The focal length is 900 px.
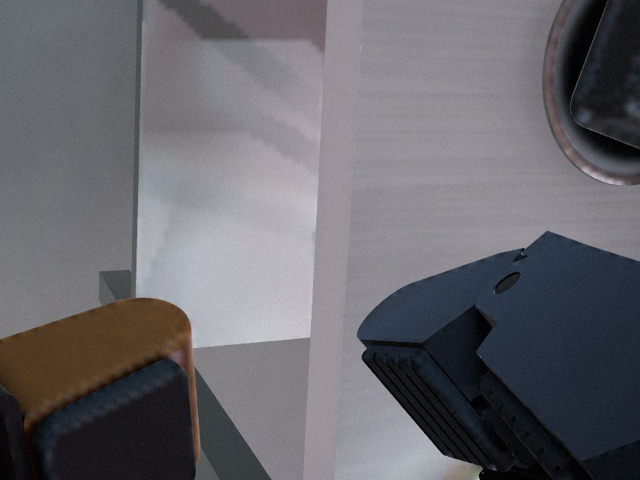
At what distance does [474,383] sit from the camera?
0.116m

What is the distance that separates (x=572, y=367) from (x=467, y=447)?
4.5 cm

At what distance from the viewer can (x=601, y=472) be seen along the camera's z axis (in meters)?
0.069

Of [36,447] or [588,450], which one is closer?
[588,450]

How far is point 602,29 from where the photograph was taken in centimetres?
37.2

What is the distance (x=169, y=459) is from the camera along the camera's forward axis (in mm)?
123

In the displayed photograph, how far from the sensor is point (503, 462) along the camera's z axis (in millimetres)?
118

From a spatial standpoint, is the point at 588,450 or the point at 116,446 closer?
the point at 588,450

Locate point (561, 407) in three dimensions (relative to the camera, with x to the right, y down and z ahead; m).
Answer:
(0.021, 0.014, 0.077)

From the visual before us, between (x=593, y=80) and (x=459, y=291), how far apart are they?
281 millimetres

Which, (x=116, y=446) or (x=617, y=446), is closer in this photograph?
(x=617, y=446)

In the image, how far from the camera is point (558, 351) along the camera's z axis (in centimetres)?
8.6

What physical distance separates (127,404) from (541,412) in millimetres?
57

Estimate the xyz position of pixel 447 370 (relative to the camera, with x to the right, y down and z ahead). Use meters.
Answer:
(0.016, 0.017, 0.116)

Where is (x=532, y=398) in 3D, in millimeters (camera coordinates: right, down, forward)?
(19, 15, 82)

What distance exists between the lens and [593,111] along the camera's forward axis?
1.232ft

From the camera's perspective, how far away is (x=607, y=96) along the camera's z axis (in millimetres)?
368

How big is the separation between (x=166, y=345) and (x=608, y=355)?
0.206ft

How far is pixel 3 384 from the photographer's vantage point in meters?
0.113

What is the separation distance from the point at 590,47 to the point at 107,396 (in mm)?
315
